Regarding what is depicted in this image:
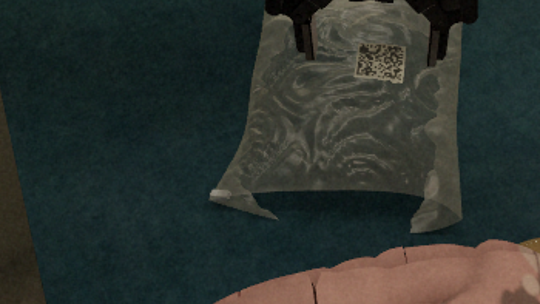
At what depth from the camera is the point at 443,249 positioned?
240 mm

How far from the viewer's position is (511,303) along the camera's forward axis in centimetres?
20.0

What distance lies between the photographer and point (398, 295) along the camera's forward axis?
8.46 inches

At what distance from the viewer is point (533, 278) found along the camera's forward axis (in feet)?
0.677

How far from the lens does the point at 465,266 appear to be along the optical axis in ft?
0.713

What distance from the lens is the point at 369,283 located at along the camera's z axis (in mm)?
217

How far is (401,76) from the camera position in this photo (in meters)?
0.517
